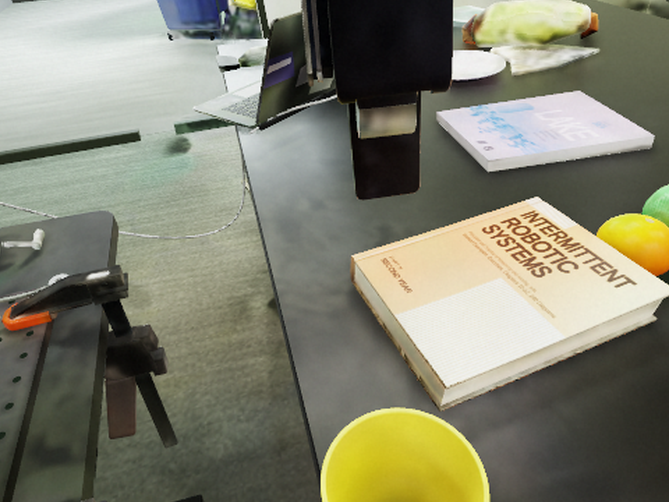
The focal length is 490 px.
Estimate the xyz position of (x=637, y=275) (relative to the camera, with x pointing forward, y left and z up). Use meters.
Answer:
(0.479, -0.293, -0.023)

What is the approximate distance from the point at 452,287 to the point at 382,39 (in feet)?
1.32

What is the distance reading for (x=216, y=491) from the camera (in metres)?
1.13

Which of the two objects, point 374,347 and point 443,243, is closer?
point 374,347

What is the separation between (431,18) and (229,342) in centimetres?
145.7

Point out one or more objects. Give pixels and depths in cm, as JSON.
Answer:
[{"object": "white blue book", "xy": [534, 138], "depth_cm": 77.8}, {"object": "yellow cup", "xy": [383, 470], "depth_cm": 28.8}, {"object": "thick book", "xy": [475, 303], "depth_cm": 46.6}, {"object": "white plate", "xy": [466, 60], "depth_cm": 115.1}]

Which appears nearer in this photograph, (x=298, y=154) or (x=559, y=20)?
(x=298, y=154)

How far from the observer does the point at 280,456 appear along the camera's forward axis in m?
1.18

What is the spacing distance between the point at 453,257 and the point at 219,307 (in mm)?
1208

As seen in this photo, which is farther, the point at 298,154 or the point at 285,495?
the point at 285,495

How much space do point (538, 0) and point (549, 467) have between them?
1.10 metres

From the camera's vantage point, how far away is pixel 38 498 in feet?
1.07

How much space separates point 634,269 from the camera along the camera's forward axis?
0.49 metres

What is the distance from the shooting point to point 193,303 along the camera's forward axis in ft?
5.34

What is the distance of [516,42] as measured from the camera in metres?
1.19

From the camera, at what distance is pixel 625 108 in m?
0.90

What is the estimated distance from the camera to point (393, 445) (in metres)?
0.28

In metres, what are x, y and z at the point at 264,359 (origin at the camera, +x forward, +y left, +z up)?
(1.424, 0.203, -0.311)
